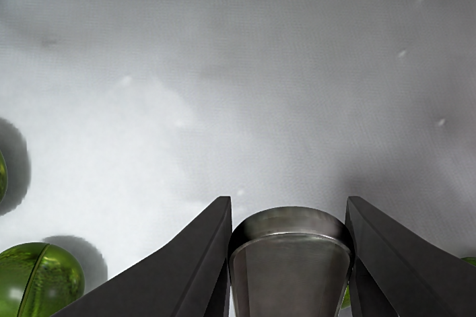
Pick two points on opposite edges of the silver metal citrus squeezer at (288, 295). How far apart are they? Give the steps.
Actual size ≈ 2.7 cm
Edge pixels: (231, 295), (344, 295)
Apparent size = 344 − 231 = 113 px
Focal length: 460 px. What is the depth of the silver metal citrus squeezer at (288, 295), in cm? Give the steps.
Depth = focal length × actual size / apparent size = 460 × 2.7 / 113 = 11.0 cm
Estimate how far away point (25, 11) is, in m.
0.299
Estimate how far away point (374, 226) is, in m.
0.083
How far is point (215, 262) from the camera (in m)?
0.080
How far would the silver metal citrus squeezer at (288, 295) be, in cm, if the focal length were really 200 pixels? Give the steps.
Depth = focal length × actual size / apparent size = 200 × 2.7 / 113 = 4.8 cm
